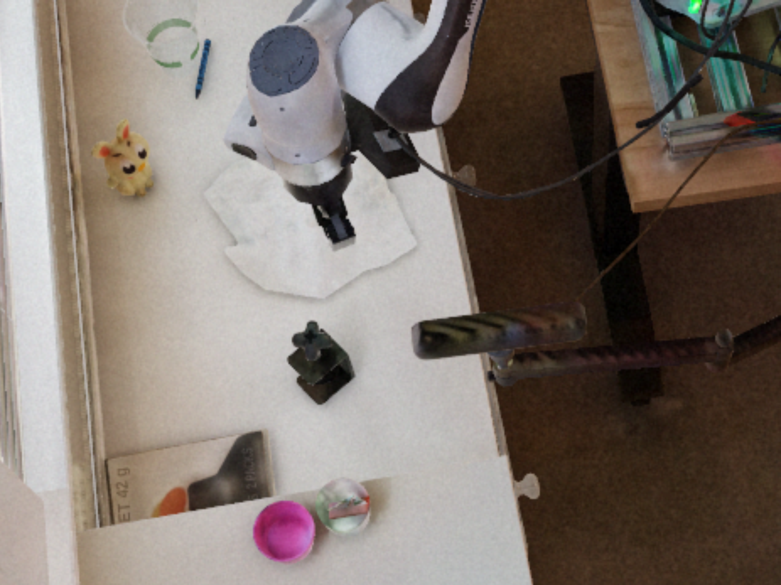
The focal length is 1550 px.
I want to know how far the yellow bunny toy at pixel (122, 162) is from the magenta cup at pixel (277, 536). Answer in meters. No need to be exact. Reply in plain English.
Roughly 0.6 meters in a straight line.
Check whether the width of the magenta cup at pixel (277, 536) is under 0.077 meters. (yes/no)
yes
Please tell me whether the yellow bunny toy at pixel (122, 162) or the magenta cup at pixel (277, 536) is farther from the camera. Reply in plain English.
The yellow bunny toy, by depth.
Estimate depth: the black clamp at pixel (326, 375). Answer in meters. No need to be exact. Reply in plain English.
Roughly 1.7 meters from the viewpoint.
